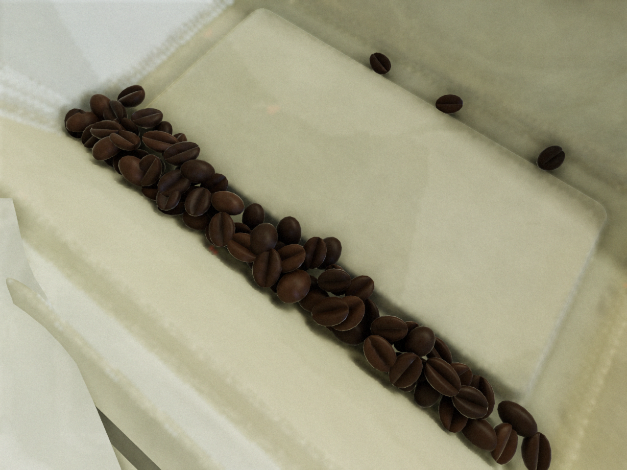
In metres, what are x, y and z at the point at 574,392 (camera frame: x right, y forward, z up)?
(0.080, 0.079, -0.048)

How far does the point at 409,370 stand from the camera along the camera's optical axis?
0.219ft

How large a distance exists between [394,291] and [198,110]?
0.095 metres

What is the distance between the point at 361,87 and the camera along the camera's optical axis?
0.102 m

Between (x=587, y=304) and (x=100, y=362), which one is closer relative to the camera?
(x=100, y=362)

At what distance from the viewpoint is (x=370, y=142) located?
3.76 inches

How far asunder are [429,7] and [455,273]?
0.100 metres

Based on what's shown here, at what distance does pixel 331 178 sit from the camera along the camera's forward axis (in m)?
0.091

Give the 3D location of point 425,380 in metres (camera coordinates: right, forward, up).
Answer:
(0.030, 0.070, -0.039)

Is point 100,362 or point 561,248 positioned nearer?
point 100,362

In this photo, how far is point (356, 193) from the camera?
90 mm

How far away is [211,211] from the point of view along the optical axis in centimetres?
8.1

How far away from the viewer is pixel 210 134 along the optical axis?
0.094 metres

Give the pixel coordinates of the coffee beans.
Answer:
(241, 246)

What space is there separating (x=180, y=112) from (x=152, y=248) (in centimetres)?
6.1

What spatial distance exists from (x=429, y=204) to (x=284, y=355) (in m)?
0.068

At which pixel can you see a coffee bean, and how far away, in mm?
(473, 407), 66 mm

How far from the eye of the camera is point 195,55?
10.8 cm

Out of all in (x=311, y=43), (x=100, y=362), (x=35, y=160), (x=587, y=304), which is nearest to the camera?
(x=100, y=362)
